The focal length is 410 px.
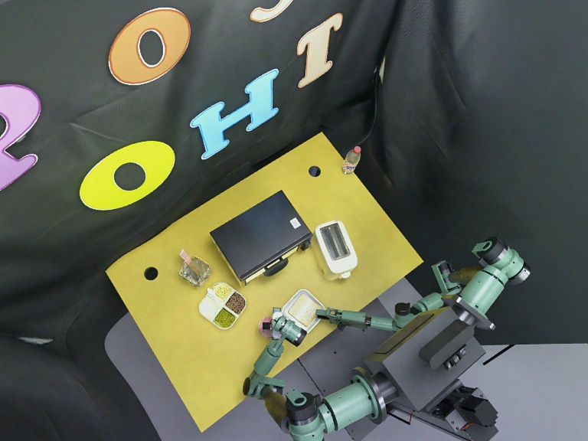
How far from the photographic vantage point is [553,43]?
3.352 ft

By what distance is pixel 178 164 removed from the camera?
1.463 metres

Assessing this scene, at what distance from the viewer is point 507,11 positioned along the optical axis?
3.602 feet

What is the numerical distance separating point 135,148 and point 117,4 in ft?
1.574

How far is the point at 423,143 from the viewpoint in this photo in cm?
173.7

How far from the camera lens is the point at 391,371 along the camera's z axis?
1.169 m

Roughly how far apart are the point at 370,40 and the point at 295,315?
124.3 centimetres

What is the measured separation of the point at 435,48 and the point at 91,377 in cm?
201.2

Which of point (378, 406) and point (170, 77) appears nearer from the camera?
point (170, 77)

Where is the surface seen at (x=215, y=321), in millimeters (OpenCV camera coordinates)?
(-330, 427, 1724)

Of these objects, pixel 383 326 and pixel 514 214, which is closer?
pixel 514 214

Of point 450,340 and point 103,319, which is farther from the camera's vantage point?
point 103,319

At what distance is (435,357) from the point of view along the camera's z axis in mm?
1024

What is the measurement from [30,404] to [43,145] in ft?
2.715

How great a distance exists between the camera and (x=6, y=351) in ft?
4.559

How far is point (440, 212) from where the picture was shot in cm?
186.9

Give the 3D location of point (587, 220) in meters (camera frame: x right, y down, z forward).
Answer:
(0.885, -0.001, 1.236)

